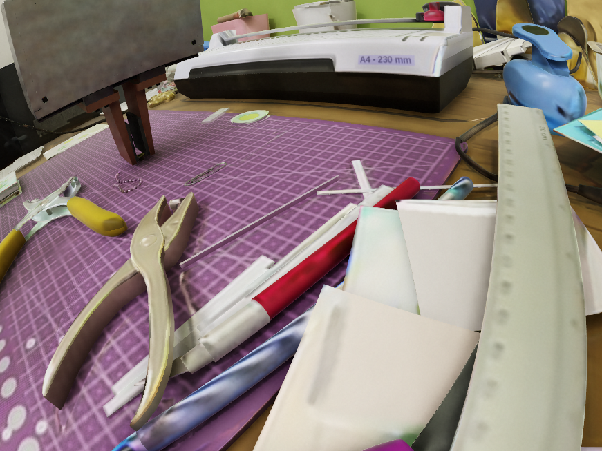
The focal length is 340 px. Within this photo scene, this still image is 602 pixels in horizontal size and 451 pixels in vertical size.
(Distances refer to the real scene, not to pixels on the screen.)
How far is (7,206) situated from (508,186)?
0.409 m

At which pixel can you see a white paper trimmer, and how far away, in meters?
(439, 70), 0.215 meters

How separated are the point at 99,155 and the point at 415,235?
0.331 metres

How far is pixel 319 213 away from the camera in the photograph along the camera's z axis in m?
0.155

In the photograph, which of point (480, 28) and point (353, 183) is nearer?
point (353, 183)

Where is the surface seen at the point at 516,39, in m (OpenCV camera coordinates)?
(0.259, -0.220, 0.301)

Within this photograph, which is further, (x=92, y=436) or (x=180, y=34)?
(x=180, y=34)

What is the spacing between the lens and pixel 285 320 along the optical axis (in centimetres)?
10.8

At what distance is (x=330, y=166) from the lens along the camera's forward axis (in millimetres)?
191

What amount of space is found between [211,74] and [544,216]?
38.8 cm

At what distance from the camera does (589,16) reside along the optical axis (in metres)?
0.237

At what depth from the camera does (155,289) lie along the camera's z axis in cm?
11.1

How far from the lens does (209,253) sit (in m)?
0.143

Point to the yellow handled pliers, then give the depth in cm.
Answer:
(92, 214), 16.8 cm

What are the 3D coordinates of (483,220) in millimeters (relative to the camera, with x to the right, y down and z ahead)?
(67, -1, 111)

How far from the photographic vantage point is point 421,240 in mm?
110

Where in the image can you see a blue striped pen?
(159,438)

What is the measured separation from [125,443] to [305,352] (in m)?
0.057

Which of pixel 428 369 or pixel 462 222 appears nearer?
pixel 428 369

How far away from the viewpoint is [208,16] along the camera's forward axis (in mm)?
658

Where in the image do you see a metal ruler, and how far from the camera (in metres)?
[519,352], 0.063 metres

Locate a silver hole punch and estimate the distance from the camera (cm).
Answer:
(149, 238), 13.5 cm
